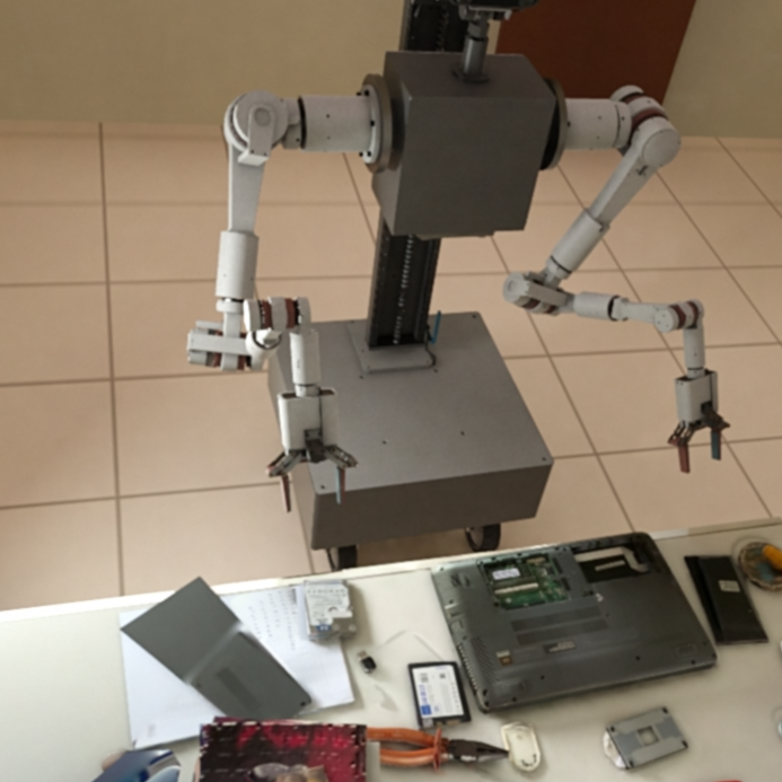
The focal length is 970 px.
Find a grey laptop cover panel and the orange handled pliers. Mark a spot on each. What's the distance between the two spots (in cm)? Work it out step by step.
Grey laptop cover panel: at (186, 622), depth ≈ 135.2 cm
Orange handled pliers: at (462, 748), depth ≈ 127.8 cm
Gap in the image plane ≈ 41.7 cm
Depth gap = 135.2 - 127.8 = 7.4 cm
Straight-line distance = √(gap in the image plane² + depth gap²) = √(41.7² + 7.4²) = 42.4 cm
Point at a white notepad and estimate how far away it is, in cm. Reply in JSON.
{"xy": [281, 614], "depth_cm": 139.1}
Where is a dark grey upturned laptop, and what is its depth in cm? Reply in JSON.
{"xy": [541, 634], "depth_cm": 142.3}
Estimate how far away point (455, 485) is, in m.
2.160
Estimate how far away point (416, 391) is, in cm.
231.0
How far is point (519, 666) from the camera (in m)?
1.378
